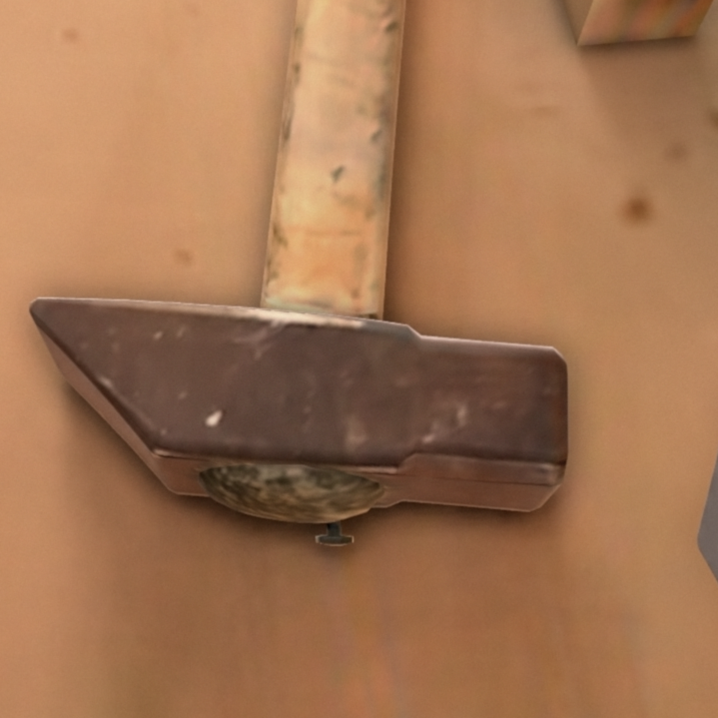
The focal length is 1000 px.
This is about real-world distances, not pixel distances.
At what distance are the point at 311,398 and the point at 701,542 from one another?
0.182ft

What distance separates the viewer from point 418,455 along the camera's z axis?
0.12 m

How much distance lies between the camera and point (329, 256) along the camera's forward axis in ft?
0.43

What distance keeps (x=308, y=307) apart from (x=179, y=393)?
20 mm

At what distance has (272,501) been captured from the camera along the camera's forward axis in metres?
0.12

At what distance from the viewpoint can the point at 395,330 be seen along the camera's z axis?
0.12 meters

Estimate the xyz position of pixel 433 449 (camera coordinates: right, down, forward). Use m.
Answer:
(0.009, 0.011, 0.120)

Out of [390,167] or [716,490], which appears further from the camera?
[390,167]

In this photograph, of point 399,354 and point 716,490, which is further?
point 399,354

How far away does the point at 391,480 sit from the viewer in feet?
0.40

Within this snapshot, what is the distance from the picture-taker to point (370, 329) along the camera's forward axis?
0.12 m

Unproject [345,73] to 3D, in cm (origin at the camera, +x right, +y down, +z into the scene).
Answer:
(-0.2, -4.0, 14.1)

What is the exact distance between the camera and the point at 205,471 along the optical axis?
12.2 centimetres

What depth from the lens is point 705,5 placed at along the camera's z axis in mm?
164

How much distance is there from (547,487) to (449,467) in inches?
0.50

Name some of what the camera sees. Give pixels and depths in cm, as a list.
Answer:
- hammer (222, 396): 12.0 cm
